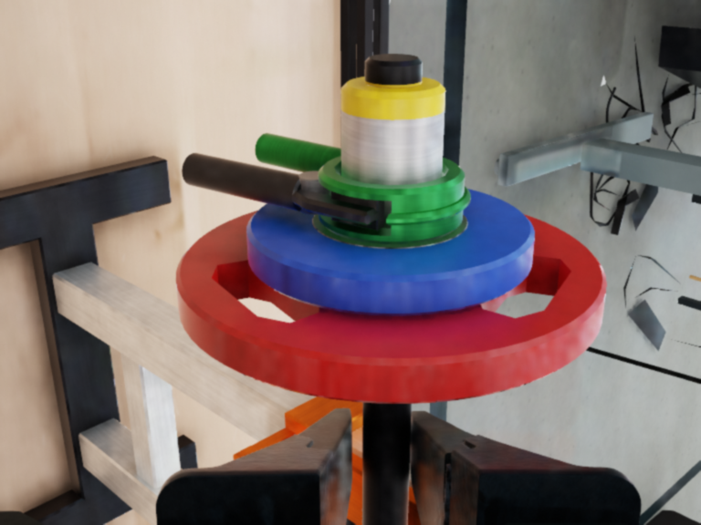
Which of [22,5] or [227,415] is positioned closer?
[227,415]

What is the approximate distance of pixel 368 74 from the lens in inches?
6.75

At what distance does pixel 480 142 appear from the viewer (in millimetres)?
2002

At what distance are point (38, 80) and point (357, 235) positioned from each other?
0.780ft

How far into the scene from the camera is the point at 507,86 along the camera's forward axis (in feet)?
6.63

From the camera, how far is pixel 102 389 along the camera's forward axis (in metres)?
0.40

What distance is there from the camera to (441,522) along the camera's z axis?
0.568 ft

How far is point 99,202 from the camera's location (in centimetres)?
37.6

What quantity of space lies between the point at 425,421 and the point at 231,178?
75 mm

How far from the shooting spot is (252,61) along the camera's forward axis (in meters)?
0.43

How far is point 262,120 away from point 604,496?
1.102 feet

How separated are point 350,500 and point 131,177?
206mm

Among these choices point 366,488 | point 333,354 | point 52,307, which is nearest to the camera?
point 333,354

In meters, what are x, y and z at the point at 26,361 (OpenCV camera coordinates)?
(-0.150, 0.046, 0.386)

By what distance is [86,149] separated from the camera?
37.9 centimetres

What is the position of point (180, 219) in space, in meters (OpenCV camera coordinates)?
(-0.087, -0.022, 0.426)

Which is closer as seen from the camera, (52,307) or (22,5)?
(22,5)
